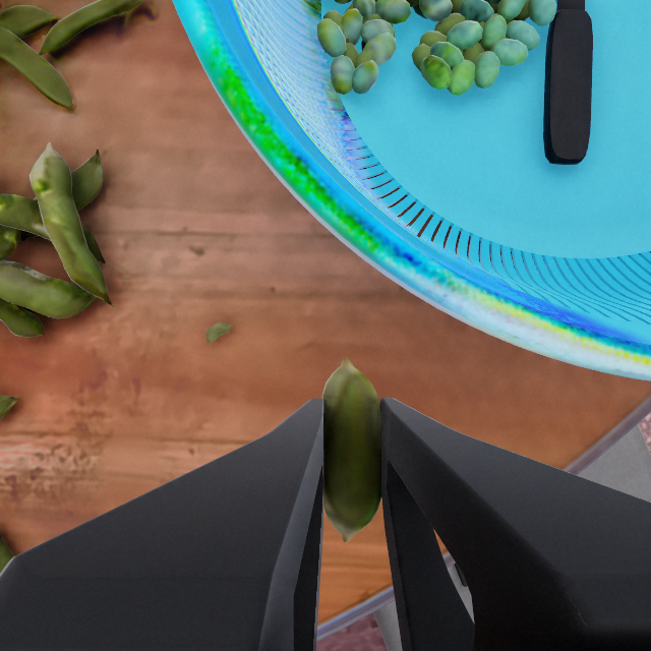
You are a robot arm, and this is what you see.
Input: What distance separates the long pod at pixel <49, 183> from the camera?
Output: Approximately 18.1 centimeters.
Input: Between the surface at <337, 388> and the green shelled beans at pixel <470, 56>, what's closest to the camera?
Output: The surface at <337, 388> is nearer the lens.
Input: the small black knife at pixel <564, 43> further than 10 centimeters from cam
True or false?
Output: True
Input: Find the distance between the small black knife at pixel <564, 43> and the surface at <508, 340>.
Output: 14.5 centimeters or so.
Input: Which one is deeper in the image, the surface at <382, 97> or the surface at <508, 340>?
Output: The surface at <382, 97> is the more distant one.
